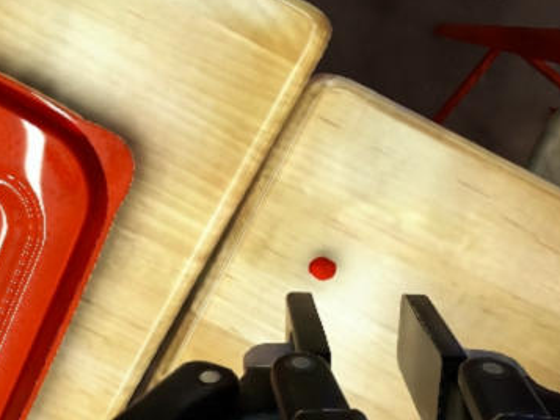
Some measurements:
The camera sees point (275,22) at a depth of 193 mm.
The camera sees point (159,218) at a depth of 208 mm.
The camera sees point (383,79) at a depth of 1150 mm.
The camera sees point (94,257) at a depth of 198 mm.
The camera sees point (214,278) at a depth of 216 mm.
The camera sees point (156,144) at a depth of 201 mm.
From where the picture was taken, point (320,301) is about 220 mm away.
